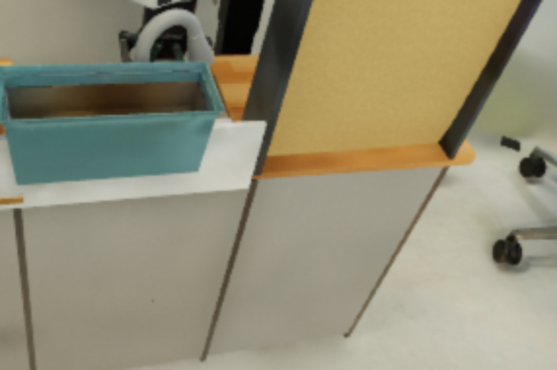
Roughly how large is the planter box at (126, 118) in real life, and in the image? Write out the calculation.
Real span ≈ 24.9 cm
Opposite edges: (2, 126), (219, 113)
Apparent span = √((219 − 2)² + (126 − 113)²) = 217 px
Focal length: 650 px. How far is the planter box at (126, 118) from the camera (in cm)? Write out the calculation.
Distance = focal length × real span ÷ apparent span = 650 × 24.9 ÷ 217 = 74.6 cm
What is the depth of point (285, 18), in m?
0.800
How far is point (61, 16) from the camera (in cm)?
211.1
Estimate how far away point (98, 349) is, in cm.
121.8
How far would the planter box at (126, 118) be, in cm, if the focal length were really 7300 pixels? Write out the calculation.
Distance = focal length × real span ÷ apparent span = 7300 × 24.9 ÷ 217 = 837.6 cm
